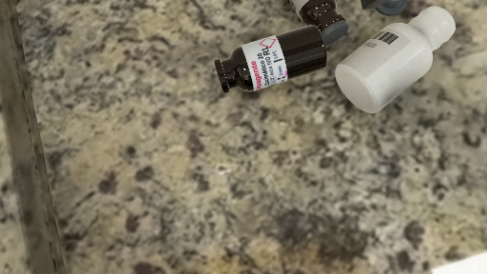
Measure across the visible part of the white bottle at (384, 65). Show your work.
Real size ≈ 3.2 cm
Edges: (365, 42), (404, 90)
Size in pixels = sqrt((404 - 365)^2 + (90 - 42)^2) = 62 px
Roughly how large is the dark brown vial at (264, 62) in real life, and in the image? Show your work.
Real size ≈ 5.8 cm
Edges: (218, 77), (325, 44)
Size in pixels = sqrt((325 - 218)^2 + (77 - 44)^2) = 112 px
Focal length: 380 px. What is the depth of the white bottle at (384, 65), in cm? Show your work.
Distance = focal length * real size / size in pixels = 380 * 3.2 / 62 = 19.6 cm
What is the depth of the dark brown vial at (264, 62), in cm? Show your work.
Distance = focal length * real size / size in pixels = 380 * 5.8 / 112 = 19.7 cm
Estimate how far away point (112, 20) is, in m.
0.236
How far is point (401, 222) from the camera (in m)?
0.201
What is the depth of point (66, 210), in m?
0.213
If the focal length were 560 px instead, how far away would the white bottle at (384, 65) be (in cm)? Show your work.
Distance = focal length * real size / size in pixels = 560 * 3.2 / 62 = 28.9 cm
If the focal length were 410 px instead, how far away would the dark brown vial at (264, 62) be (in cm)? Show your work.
Distance = focal length * real size / size in pixels = 410 * 5.8 / 112 = 21.2 cm
